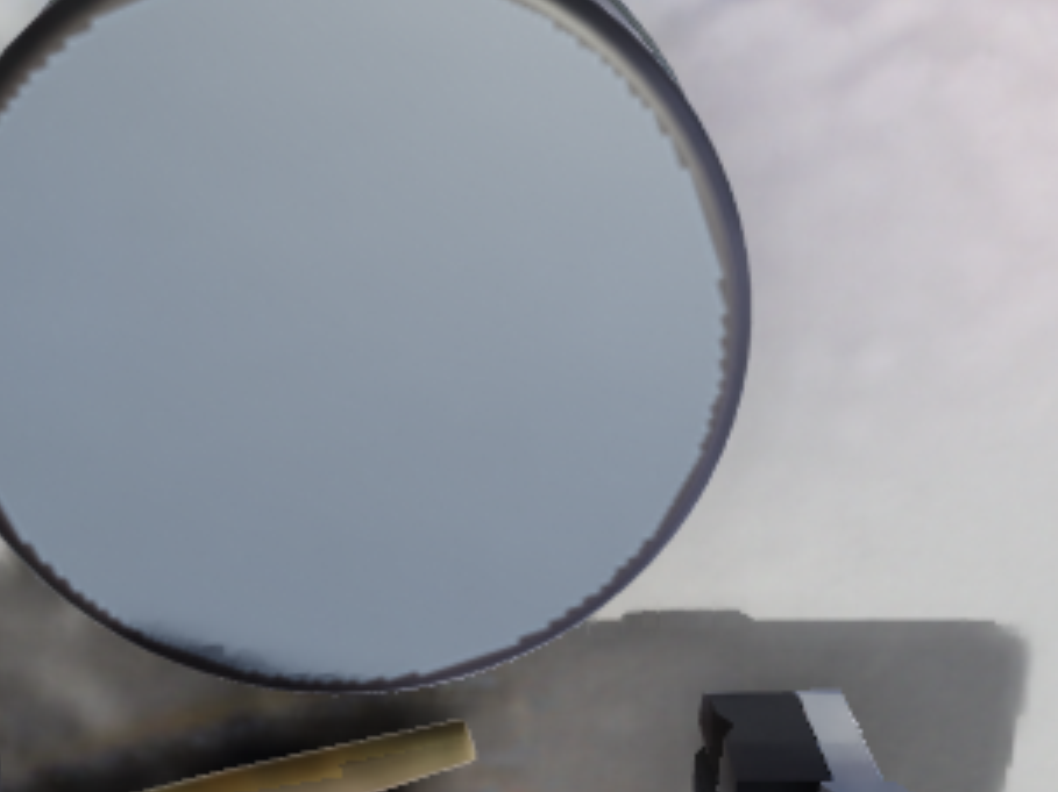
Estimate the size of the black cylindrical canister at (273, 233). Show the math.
Real span ~ 7.9 cm
Edge pixels: (45, 5), (626, 585)
Span in the image = sqrt((626 - 45)**2 + (585 - 5)**2) = 821 px
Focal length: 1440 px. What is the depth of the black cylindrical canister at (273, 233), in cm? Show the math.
Distance = focal length * real span / span in the image = 1440 * 7.9 / 821 = 13.9 cm
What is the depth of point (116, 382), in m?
0.139
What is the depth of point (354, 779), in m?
0.183
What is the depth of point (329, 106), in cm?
12.7
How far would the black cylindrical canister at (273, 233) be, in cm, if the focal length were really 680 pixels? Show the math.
Distance = focal length * real span / span in the image = 680 * 7.9 / 821 = 6.5 cm
